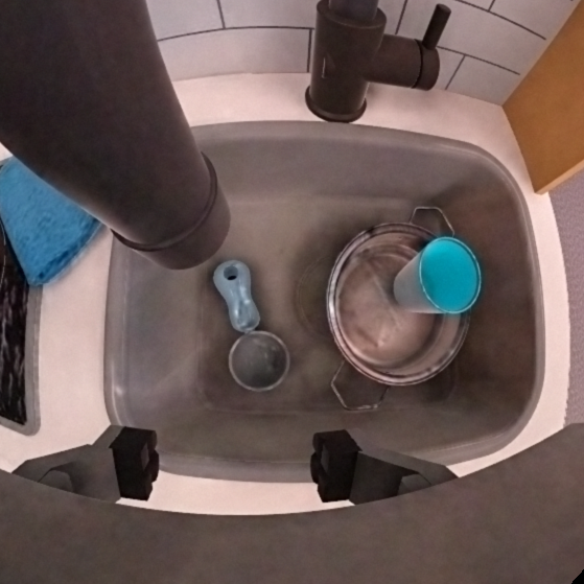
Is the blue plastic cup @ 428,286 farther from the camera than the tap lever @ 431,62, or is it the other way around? the blue plastic cup
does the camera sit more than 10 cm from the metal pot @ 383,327 yes
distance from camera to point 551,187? 14.2 cm
